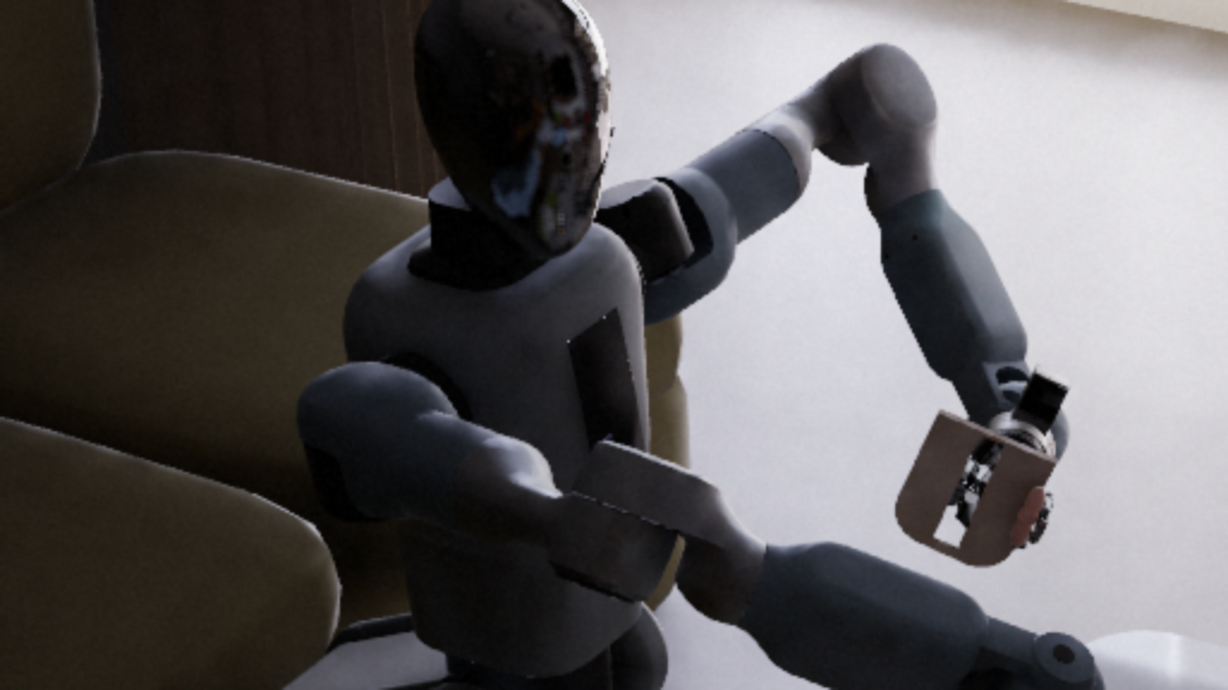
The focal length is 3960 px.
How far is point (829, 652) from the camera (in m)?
3.086
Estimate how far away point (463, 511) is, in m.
3.172
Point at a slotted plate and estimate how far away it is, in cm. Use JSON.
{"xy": [918, 504], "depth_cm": 352.8}
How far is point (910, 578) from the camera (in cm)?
309.6
